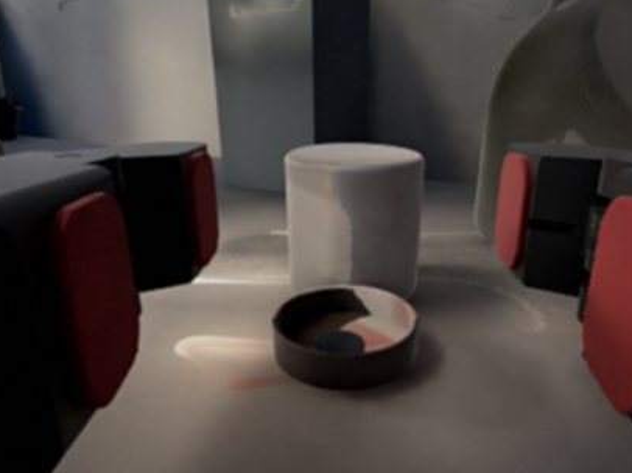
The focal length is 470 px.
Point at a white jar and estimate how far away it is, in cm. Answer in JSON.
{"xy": [379, 195], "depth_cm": 20.6}
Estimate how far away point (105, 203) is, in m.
0.081
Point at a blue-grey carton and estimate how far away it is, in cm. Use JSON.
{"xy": [262, 25], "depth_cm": 40.2}
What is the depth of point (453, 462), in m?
0.141
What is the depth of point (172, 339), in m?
0.205
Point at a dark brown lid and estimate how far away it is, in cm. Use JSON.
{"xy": [357, 310], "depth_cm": 22.3}
